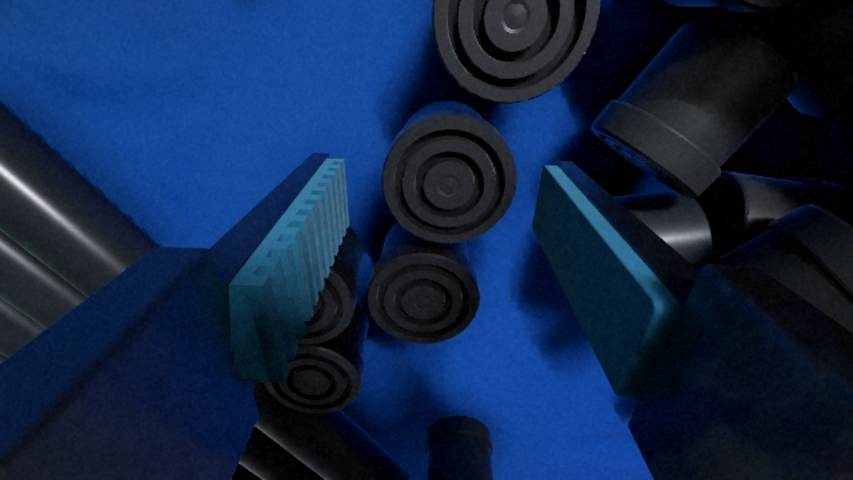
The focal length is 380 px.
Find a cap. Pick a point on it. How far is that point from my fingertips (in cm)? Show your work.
Where the fingertips would meet: at (440, 193), depth ≈ 8.8 cm
Cap: at (457, 162), depth ≈ 8.9 cm
Ahead = object depth - fingertip depth = 8.9 - 8.8 = 0.1 cm
Right of the fingertips ≈ 0.4 cm
Down from the fingertips ≈ -0.8 cm
Distance = sqrt(ahead^2 + right^2 + down^2) = sqrt(0.1^2 + 0.4^2 + (-0.8)^2) = 0.9 cm
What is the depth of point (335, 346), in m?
0.122
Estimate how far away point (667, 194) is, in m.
0.110
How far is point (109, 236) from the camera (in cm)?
11.6
